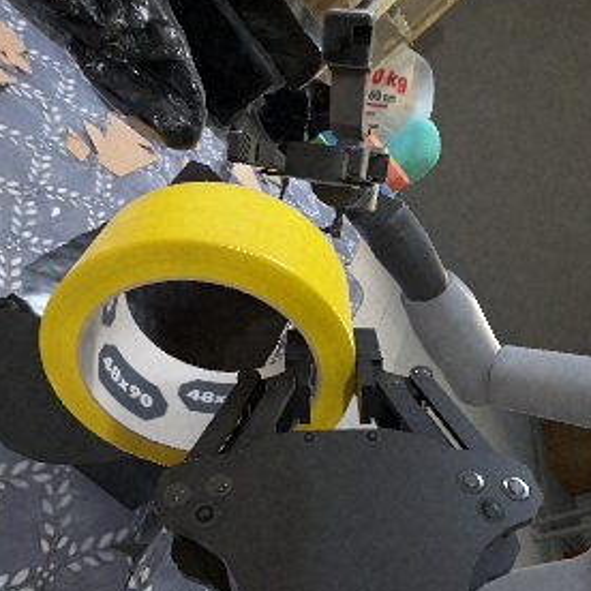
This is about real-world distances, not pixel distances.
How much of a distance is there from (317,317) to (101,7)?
64.8 cm

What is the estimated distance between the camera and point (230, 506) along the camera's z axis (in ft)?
0.357

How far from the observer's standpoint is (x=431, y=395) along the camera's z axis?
0.140 metres

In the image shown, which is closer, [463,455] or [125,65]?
[463,455]

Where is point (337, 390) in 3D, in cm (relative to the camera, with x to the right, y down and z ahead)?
(1.5, 3.3, 16.4)

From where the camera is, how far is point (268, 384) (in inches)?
5.70

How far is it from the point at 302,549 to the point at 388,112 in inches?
48.21

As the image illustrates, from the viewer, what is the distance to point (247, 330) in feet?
1.376

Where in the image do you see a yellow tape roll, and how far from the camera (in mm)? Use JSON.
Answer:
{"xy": [172, 407], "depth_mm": 198}

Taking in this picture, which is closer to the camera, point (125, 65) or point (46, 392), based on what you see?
point (46, 392)

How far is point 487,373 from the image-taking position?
2.004 feet

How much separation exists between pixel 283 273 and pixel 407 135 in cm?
108.3

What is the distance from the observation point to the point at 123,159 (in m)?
0.597

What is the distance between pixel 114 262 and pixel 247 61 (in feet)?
2.277

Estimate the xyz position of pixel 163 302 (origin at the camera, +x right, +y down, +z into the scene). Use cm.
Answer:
(-10.1, 0.5, 36.7)

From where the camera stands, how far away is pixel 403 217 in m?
0.543

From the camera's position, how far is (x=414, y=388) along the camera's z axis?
0.146 metres

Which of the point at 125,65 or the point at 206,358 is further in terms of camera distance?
the point at 125,65
